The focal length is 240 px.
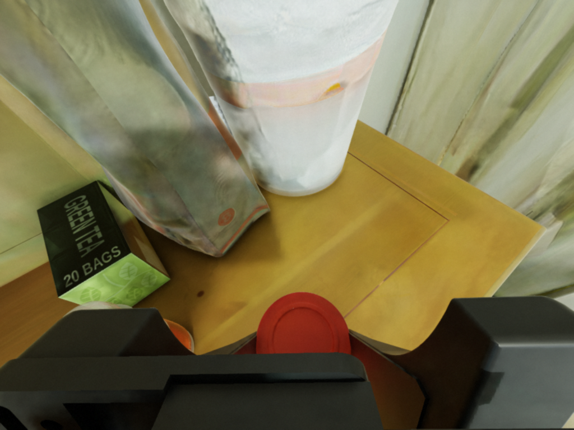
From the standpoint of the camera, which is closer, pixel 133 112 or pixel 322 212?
pixel 133 112

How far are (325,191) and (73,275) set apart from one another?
31.1cm

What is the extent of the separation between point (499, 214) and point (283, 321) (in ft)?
1.15

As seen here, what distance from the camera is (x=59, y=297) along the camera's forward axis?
215 millimetres

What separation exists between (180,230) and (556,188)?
3.242ft

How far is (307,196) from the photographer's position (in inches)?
14.25

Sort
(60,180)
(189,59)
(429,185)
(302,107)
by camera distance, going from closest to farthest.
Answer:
(302,107) → (60,180) → (429,185) → (189,59)

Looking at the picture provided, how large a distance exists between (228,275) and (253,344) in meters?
0.18

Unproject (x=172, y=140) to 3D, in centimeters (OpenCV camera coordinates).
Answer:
(-9.8, -6.4, 20.5)

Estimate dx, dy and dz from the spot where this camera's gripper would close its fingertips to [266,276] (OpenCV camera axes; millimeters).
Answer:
(-34, 2, 147)

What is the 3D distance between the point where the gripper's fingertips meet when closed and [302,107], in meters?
0.20

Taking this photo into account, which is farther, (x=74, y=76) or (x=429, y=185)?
(x=429, y=185)

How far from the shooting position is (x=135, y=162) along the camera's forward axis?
0.615 feet

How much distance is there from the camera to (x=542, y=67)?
519 millimetres

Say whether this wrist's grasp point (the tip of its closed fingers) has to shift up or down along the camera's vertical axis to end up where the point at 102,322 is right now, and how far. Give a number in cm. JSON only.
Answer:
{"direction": "up", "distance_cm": 5.4}

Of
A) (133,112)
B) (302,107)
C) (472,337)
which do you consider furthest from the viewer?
(302,107)

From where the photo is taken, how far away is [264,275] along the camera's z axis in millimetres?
297

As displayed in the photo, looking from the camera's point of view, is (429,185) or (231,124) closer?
(231,124)

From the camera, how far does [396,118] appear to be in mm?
912

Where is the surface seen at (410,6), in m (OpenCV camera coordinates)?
(0.318, -0.540, 0.615)

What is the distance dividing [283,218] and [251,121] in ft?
0.46

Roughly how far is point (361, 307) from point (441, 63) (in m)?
0.81

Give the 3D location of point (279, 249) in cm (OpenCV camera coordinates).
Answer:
(-1.0, 4.6, 31.5)

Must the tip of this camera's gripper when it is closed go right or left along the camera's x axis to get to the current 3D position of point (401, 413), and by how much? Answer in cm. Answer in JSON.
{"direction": "right", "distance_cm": 2.5}

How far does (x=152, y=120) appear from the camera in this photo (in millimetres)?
188

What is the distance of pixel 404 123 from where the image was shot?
91.4cm

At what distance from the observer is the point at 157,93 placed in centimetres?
18.6
